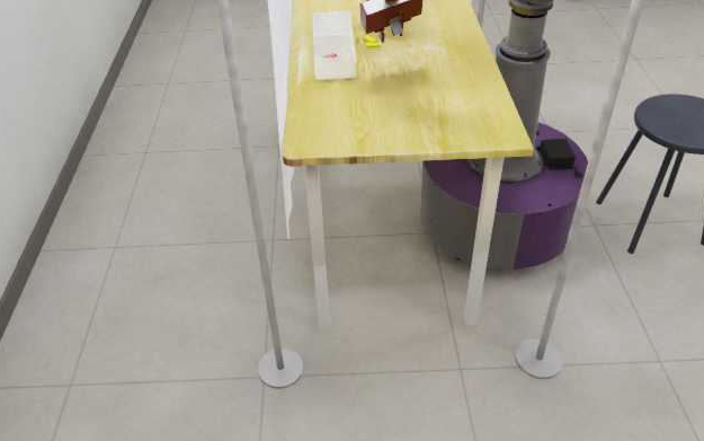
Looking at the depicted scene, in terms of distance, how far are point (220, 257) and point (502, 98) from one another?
1.179 meters

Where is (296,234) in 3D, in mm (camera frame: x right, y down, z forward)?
(-212, 49, 2459)

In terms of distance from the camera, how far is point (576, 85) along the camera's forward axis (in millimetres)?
3188

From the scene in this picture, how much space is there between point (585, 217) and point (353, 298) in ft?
3.147

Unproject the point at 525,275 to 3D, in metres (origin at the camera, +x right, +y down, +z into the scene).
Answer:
(0.597, 0.189, 2.283)

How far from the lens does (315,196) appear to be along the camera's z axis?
173.5cm

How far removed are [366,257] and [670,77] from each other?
191.8 cm

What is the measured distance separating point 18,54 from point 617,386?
2.311 m

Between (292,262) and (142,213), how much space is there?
0.681m

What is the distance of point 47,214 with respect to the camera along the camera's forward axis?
8.160ft

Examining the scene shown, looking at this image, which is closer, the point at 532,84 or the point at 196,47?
the point at 532,84

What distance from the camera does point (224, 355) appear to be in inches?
80.93

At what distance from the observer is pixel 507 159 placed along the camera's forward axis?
2149 millimetres

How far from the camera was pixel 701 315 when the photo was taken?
7.041ft

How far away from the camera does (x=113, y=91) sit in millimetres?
3260

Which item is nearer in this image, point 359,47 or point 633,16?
point 633,16

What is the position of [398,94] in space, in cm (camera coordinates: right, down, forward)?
(12.6, -35.0, 179.0)

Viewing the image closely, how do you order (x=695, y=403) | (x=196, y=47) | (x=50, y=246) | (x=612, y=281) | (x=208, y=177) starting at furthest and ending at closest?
(x=196, y=47) > (x=208, y=177) > (x=50, y=246) > (x=612, y=281) > (x=695, y=403)

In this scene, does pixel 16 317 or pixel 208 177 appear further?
pixel 208 177

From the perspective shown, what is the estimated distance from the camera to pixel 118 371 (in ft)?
6.619

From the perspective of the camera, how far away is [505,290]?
2236mm

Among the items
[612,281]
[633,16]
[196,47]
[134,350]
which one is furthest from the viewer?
[196,47]

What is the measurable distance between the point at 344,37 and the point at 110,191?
4.281ft
